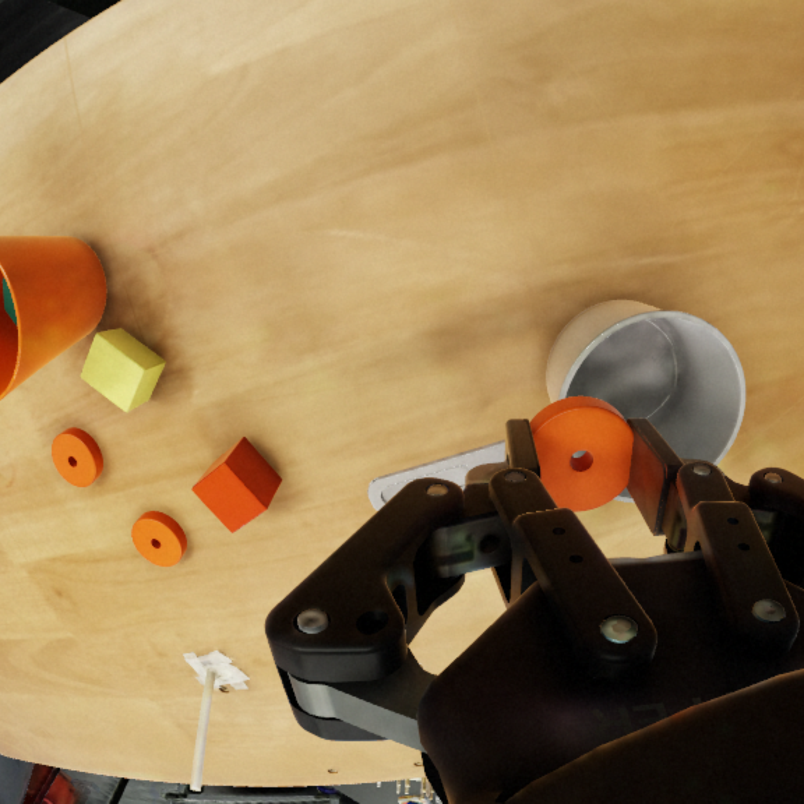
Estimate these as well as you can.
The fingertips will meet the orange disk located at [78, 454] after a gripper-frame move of 269 mm left, 47 mm down and 80 mm forward.
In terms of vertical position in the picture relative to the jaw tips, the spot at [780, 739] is further down.
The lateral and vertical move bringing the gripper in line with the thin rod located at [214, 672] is 224 mm left and 228 mm down.
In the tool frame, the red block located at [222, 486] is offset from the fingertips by 158 mm left, 52 mm down and 62 mm forward.
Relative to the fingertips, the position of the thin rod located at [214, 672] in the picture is lower.
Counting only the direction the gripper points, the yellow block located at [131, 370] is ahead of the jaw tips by 64 mm.
